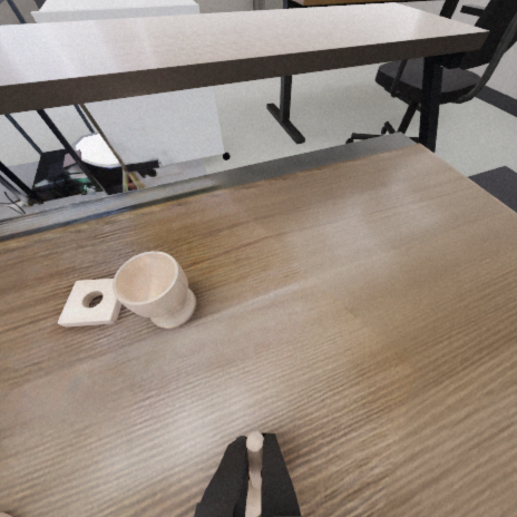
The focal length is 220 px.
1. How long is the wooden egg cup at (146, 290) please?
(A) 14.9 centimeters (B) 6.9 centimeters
B
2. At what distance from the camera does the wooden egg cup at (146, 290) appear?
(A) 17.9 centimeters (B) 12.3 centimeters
A
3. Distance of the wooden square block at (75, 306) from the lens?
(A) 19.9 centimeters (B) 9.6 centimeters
A
